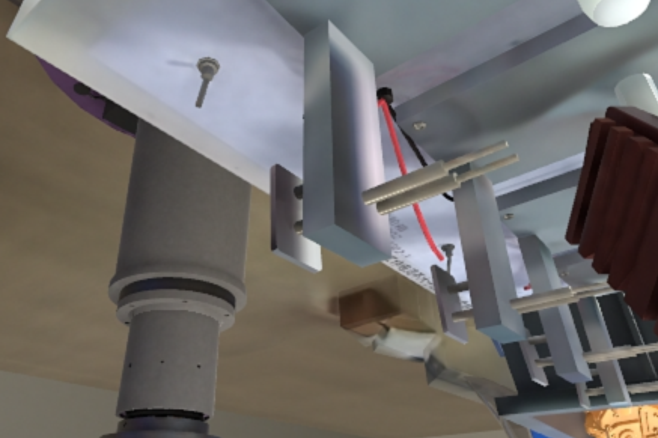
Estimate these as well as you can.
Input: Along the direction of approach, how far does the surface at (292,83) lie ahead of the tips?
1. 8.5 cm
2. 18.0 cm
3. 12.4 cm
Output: 3.
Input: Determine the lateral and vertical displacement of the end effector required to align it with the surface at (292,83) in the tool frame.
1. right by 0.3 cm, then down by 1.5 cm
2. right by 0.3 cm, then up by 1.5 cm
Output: 1.
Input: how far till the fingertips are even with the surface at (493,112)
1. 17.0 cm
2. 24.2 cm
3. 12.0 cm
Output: 3.
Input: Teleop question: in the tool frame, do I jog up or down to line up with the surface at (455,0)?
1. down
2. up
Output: 2.
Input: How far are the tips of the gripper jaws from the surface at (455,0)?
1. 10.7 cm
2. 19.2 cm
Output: 1.
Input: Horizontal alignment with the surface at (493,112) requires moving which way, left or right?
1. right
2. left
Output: 1.
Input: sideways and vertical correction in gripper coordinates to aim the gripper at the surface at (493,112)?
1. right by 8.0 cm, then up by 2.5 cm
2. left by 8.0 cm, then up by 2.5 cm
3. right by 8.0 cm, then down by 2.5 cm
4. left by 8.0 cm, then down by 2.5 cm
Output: 3.
